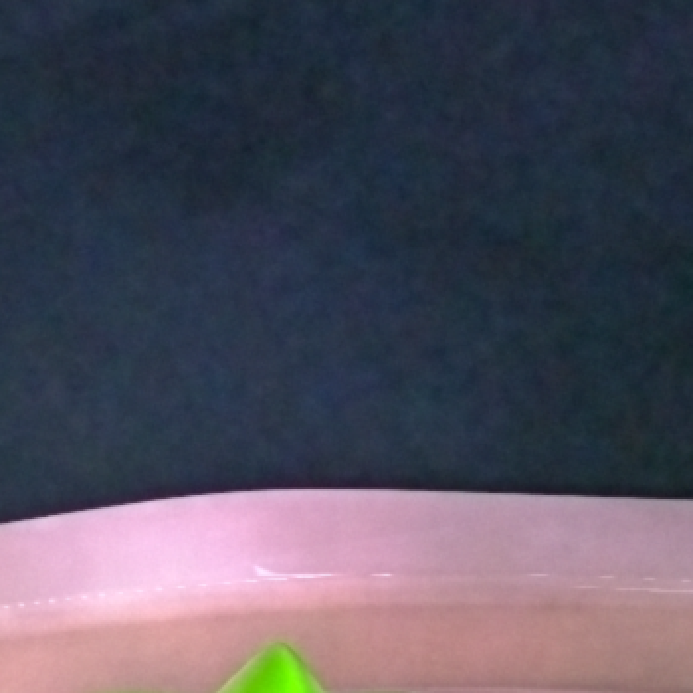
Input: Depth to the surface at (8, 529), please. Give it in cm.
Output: About 14.2 centimeters
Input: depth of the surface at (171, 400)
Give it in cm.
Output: About 17.2 centimeters
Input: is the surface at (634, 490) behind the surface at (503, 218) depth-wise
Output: No
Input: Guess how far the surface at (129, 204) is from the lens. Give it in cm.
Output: About 19.7 centimeters
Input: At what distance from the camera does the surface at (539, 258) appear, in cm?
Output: About 19.4 centimeters
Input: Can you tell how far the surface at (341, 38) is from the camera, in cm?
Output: About 23.0 centimeters
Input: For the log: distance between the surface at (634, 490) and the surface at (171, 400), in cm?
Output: About 6.1 centimeters
